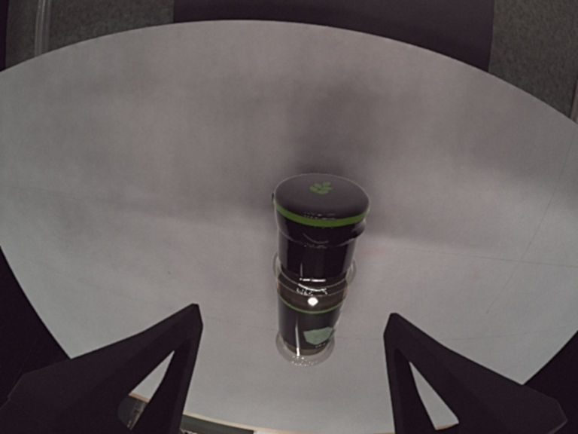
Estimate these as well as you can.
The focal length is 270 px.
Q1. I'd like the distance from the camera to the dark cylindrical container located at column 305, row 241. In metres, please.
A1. 0.102 m

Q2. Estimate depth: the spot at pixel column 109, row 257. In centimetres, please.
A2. 17.6 cm

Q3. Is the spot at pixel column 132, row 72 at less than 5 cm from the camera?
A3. no

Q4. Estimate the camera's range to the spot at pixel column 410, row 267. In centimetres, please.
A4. 15.4 cm

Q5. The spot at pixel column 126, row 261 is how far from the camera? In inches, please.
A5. 6.9 in

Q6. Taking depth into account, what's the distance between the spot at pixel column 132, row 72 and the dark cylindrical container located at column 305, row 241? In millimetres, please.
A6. 122 mm

